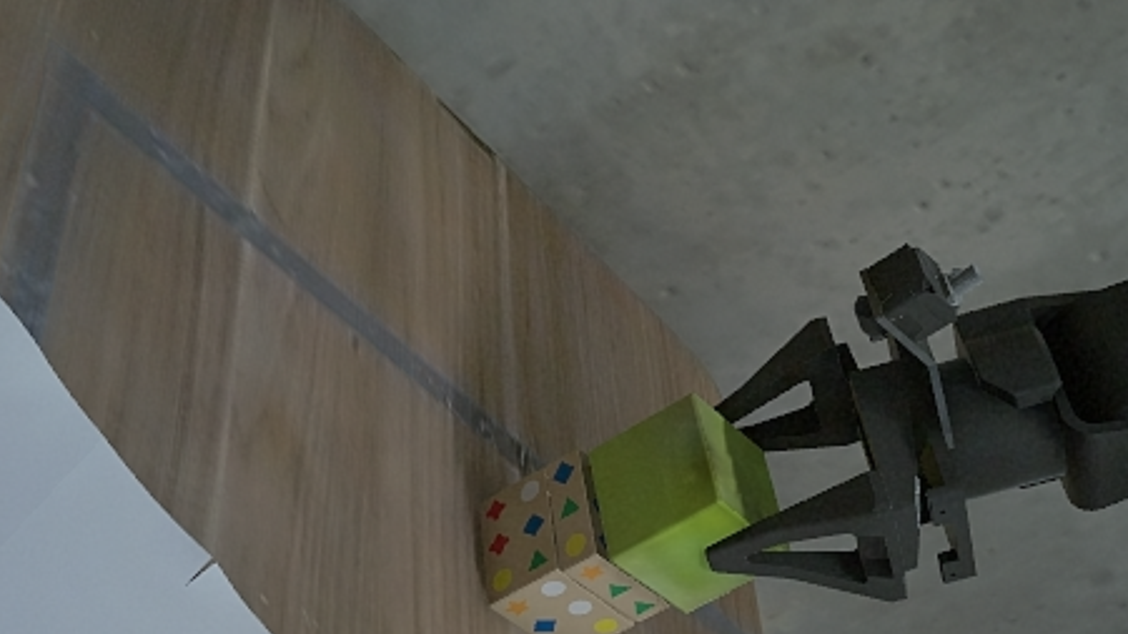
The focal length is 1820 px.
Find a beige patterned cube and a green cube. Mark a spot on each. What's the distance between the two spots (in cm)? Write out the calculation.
Beige patterned cube: at (552, 522), depth ≈ 74.7 cm
Green cube: at (650, 469), depth ≈ 73.0 cm
Gap in the image plane ≈ 4.6 cm
Depth gap = 74.7 − 73.0 = 1.7 cm
Distance = √(gap in the image plane² + depth gap²) = √(4.6² + 1.7²) = 4.9 cm
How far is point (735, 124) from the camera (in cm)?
100.2
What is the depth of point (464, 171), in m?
0.95
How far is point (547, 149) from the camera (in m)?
1.00
